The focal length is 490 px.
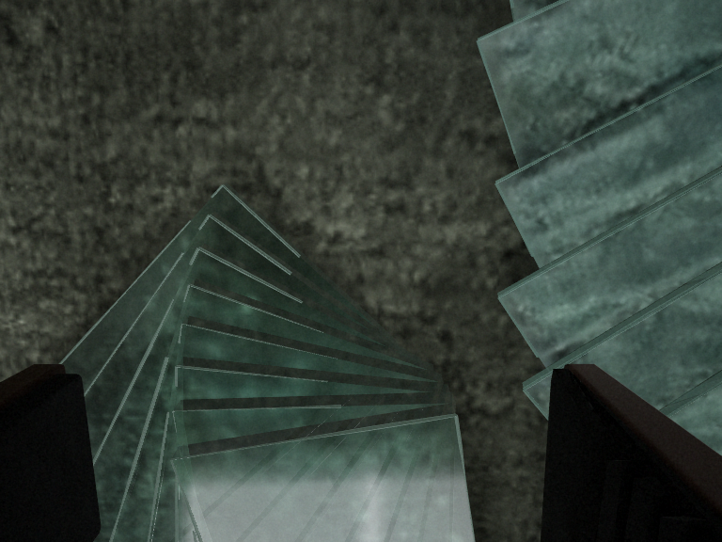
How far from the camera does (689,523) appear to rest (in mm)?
38

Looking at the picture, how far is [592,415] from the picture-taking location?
0.180 feet

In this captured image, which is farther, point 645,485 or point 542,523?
point 542,523

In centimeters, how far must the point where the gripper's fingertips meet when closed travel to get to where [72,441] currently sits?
3.2

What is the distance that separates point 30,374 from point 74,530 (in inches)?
0.86

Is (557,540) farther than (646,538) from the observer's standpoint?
Yes

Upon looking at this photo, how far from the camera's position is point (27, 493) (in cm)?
5.6

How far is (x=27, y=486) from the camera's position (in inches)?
2.20

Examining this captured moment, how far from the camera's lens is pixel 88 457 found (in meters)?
0.07

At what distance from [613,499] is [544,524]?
1.02 inches

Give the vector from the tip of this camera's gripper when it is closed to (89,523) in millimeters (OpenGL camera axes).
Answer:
(-32, -10, 1)

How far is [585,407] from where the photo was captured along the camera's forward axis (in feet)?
0.19

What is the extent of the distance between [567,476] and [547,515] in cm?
1.0

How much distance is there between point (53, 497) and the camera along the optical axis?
6.1 cm

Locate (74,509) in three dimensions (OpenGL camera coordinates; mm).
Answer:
(-38, -32, -65)

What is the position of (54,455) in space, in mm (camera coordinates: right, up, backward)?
(-38, -23, -61)

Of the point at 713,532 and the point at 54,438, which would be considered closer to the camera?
the point at 713,532

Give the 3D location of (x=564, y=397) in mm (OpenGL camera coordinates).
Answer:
(26, -16, -62)

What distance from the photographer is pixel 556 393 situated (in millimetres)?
65

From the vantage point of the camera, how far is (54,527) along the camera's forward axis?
0.06m

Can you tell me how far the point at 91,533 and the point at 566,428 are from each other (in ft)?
0.22

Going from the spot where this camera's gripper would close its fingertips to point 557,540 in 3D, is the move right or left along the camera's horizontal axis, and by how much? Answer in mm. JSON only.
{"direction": "right", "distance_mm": 33}

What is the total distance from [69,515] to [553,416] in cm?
6.6
